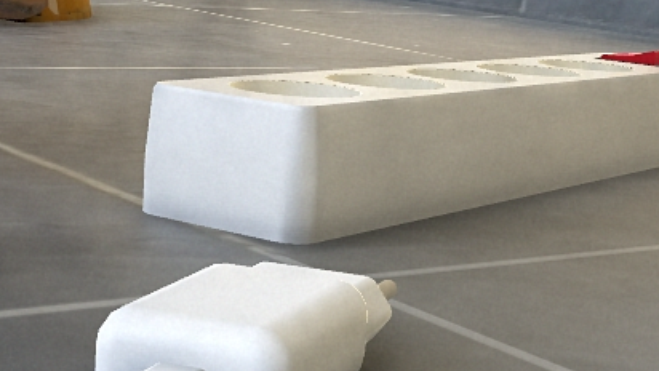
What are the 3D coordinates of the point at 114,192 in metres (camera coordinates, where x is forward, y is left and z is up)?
(0.440, 0.061, -0.002)

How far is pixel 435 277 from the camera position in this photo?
36.1cm

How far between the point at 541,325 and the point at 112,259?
0.337ft

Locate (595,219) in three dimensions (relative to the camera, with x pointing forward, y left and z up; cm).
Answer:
(44.8, -7.9, -1.0)

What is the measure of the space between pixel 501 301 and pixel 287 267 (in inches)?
2.83

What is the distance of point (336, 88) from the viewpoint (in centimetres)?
43.4

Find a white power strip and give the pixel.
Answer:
[512,133]

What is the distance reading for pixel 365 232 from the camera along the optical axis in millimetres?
408

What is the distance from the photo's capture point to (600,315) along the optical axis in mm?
335

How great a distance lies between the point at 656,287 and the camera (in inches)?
14.41

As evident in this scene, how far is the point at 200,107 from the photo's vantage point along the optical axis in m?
0.400

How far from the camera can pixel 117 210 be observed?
416mm

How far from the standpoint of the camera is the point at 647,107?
21.42 inches
